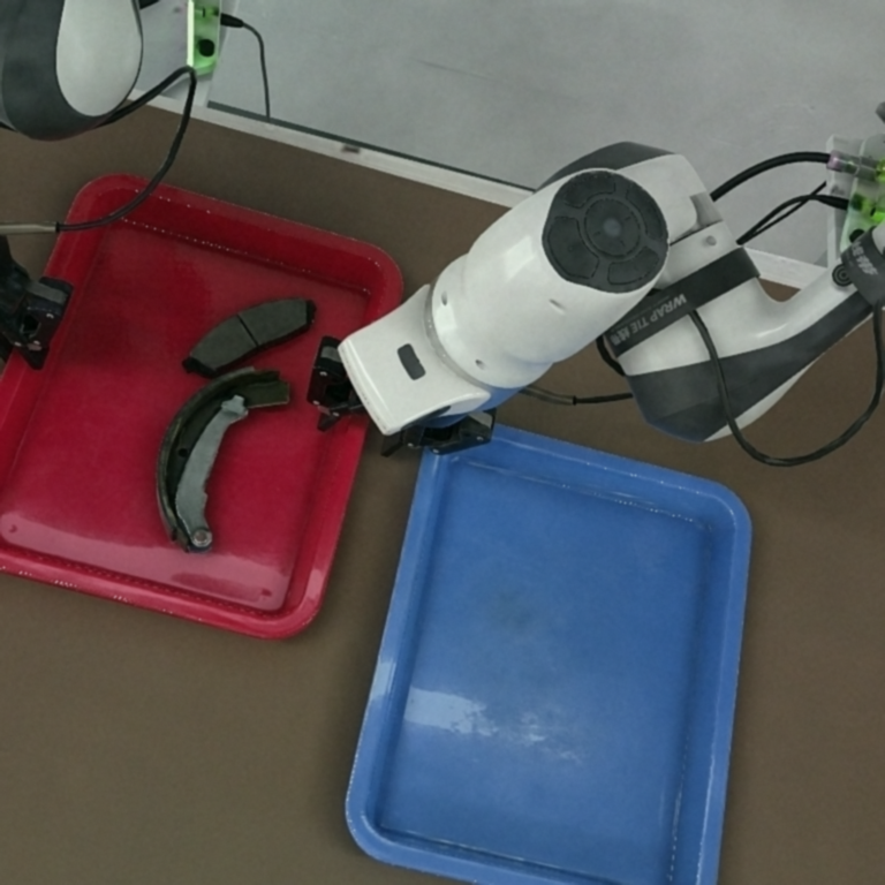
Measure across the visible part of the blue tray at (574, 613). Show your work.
Physical size ≈ 26.2 cm
Opposite edges: (383, 631), (733, 709)
Apparent size = √((733 − 383)² + (709 − 631)²) = 359 px
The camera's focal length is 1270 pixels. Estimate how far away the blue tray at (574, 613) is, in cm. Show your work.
Depth = focal length × physical size / apparent size = 1270 × 26.2 / 359 = 92.7 cm
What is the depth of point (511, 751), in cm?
91.6
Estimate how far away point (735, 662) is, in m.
0.943
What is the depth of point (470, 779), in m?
0.903
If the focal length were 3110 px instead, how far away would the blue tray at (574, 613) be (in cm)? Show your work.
Depth = focal length × physical size / apparent size = 3110 × 26.2 / 359 = 227.0 cm
